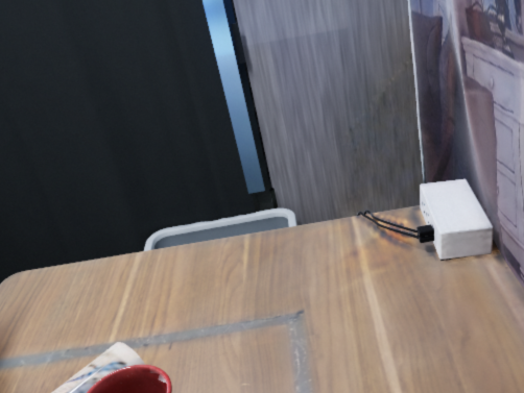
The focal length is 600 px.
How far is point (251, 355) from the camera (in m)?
0.716
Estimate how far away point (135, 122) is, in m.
2.009
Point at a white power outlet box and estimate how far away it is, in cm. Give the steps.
Location: (460, 209)
Edge pixels: (426, 222), (486, 214)
Span in pixels = √((486 − 426)² + (222 − 214)²) = 61 px
True span ≈ 8.8 cm
Depth = focal length × true span / span in pixels = 600 × 8.8 / 61 = 86.6 cm
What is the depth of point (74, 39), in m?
1.840
